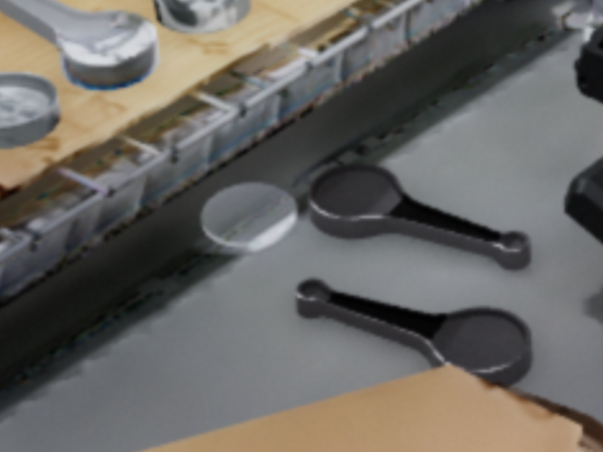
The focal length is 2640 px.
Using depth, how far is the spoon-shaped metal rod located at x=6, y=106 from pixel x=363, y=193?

about 24 centimeters

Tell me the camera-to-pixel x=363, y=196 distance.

about 156 centimeters

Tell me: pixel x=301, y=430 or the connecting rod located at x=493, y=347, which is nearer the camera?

pixel x=301, y=430

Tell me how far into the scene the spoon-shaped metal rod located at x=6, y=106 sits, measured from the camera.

about 143 centimeters

